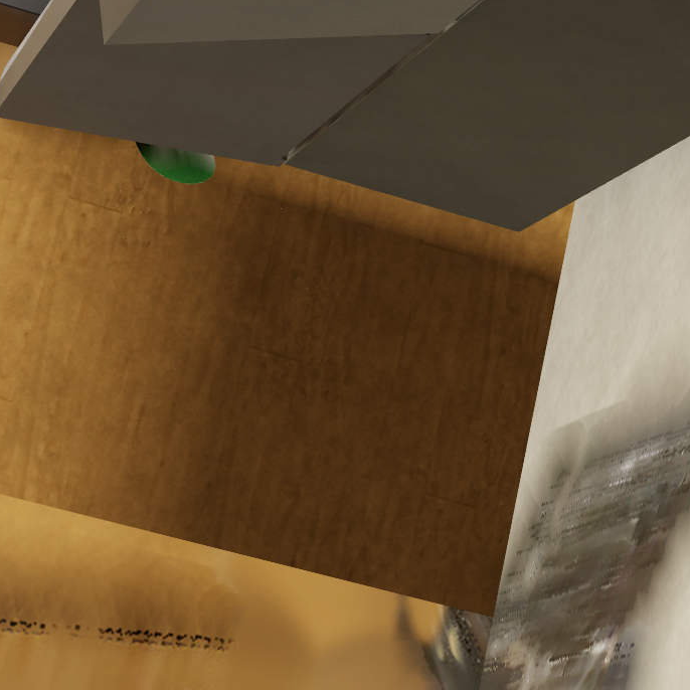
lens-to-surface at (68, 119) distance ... 471 cm
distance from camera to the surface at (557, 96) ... 427 cm
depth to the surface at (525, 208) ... 490 cm
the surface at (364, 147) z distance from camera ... 474 cm
